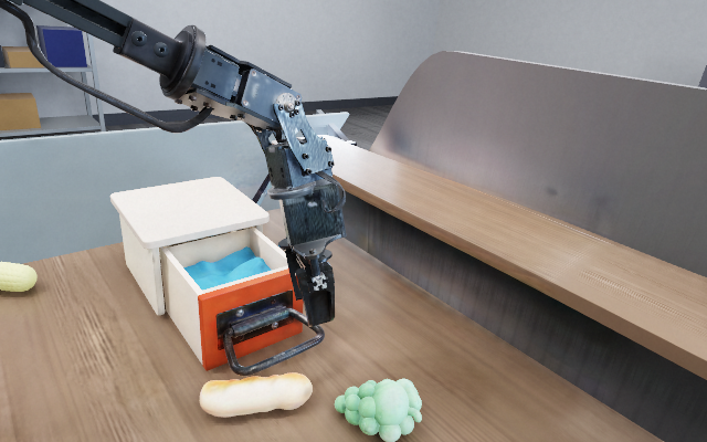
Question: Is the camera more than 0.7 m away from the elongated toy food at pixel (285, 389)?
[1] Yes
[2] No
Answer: 2

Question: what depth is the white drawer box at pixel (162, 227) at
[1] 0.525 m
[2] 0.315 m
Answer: 1

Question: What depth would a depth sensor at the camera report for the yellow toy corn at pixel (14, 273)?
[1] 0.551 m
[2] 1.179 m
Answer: 1

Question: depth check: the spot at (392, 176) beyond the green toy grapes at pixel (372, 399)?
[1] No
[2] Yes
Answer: 2

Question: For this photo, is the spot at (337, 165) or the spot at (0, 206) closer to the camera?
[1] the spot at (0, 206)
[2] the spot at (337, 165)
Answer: 2

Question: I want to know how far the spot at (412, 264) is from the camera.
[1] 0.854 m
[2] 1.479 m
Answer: 1

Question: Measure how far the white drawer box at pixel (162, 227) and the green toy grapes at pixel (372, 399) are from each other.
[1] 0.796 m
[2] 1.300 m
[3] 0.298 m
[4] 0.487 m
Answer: 3

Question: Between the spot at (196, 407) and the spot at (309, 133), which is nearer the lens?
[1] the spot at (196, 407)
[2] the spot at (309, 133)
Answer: 2

